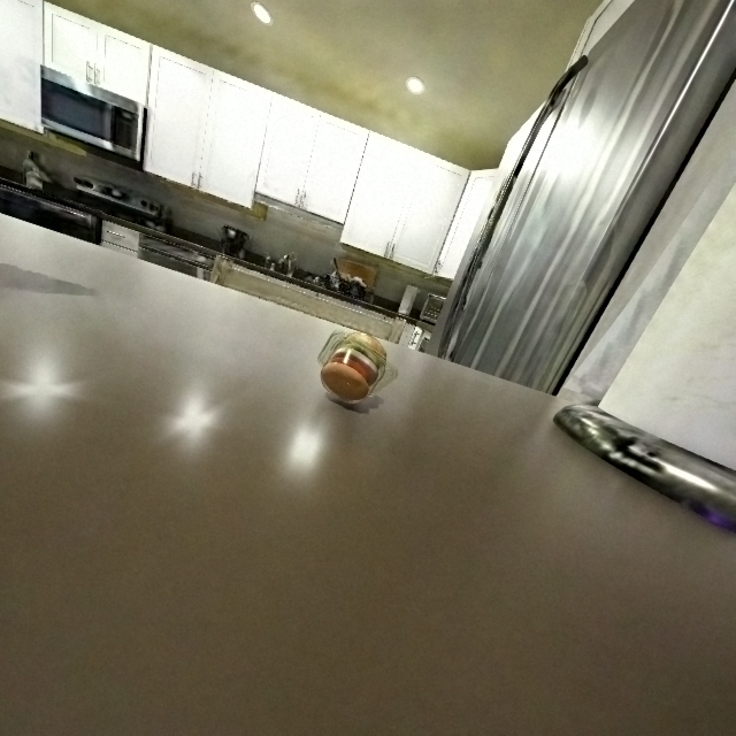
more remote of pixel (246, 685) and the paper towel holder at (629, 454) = the paper towel holder at (629, 454)
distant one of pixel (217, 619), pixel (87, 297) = pixel (87, 297)
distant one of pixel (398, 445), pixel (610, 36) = pixel (610, 36)
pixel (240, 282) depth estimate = 54.6 cm
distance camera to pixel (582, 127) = 61.0 cm
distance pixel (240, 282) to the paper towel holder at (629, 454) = 63.5 cm
